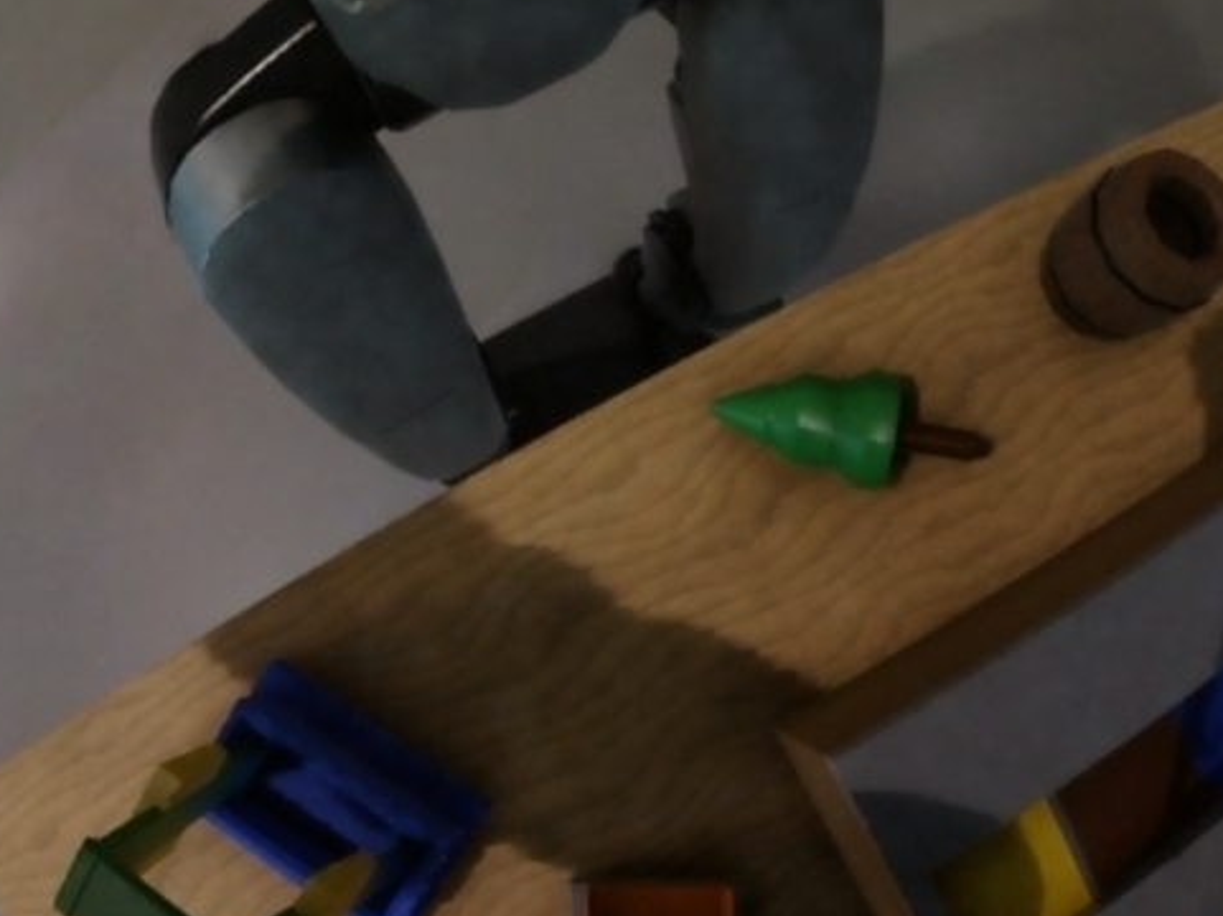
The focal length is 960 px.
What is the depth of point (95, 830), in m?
0.227
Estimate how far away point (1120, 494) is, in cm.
24.6
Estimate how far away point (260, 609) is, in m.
0.233
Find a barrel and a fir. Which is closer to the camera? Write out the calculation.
Barrel: pixel (1140, 240), depth ≈ 19.7 cm
Fir: pixel (819, 413), depth ≈ 22.0 cm
Depths: 19.7 < 22.0
Closer: barrel
